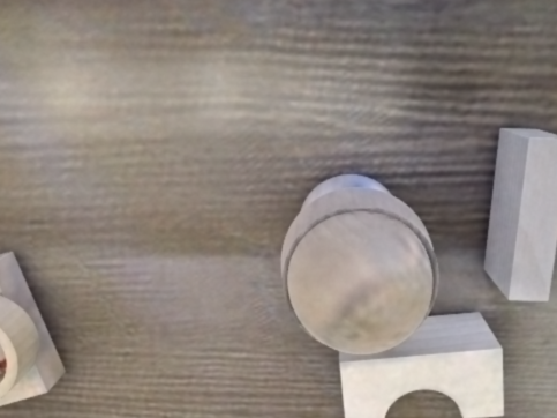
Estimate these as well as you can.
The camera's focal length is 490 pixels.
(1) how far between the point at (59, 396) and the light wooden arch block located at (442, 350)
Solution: 174 mm.
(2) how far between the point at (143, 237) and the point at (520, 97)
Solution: 164 mm.
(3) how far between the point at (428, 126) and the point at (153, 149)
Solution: 111 mm.
